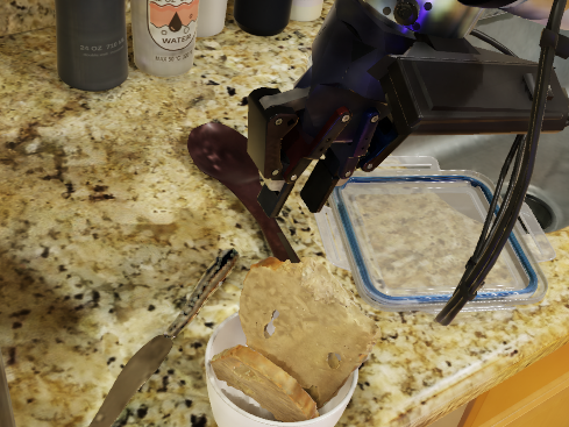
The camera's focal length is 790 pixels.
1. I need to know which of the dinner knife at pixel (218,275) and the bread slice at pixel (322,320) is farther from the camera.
The dinner knife
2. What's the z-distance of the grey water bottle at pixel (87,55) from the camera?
Roughly 32.4 inches
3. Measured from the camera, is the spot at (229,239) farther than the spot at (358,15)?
Yes
